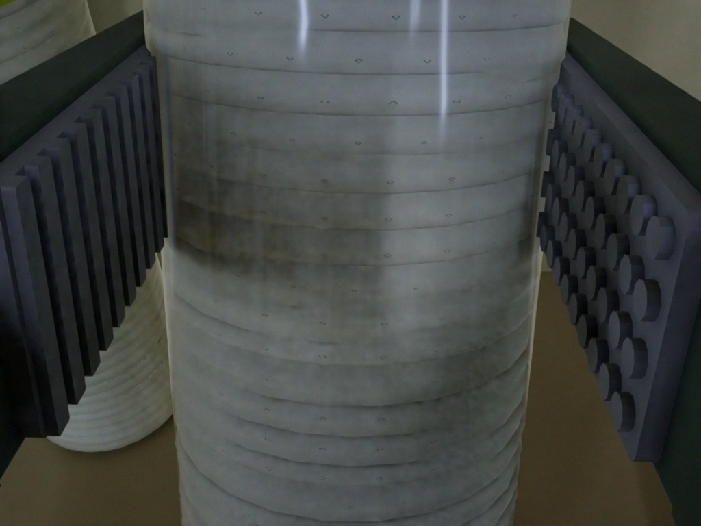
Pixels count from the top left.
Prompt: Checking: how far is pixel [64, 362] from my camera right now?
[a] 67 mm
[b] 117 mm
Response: a

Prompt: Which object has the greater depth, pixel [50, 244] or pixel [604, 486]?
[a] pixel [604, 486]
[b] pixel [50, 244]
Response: a

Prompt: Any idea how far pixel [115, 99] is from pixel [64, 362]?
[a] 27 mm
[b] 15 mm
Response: a

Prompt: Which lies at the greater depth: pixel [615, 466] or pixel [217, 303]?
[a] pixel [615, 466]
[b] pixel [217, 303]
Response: a

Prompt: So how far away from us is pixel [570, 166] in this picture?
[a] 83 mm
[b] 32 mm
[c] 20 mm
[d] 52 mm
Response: a

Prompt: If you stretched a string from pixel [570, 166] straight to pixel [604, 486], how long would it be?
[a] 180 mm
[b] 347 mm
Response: a

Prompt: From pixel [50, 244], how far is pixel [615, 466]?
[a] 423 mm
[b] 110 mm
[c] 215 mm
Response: c

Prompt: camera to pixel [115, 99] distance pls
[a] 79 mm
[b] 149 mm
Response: a

